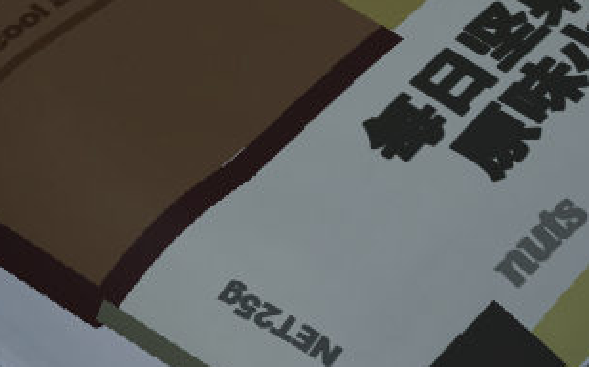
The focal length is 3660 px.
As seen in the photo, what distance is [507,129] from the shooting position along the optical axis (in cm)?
36.7

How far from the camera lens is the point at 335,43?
37.3 centimetres

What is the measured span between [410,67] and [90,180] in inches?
1.41

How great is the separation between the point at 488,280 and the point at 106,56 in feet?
0.150

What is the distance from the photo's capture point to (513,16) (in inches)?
14.83

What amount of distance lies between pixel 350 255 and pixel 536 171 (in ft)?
0.076

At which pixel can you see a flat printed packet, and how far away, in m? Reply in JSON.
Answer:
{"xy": [400, 322], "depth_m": 0.351}

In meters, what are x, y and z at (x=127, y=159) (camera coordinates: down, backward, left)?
(-0.002, -0.360, 0.016)

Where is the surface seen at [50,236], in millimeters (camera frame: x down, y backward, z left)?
(5, -358, 24)

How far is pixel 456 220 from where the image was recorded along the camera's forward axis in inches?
14.15

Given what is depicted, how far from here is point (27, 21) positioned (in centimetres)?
37.4

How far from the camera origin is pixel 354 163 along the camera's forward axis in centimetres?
36.2

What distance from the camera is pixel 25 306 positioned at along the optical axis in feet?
1.171

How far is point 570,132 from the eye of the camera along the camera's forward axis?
0.368 meters
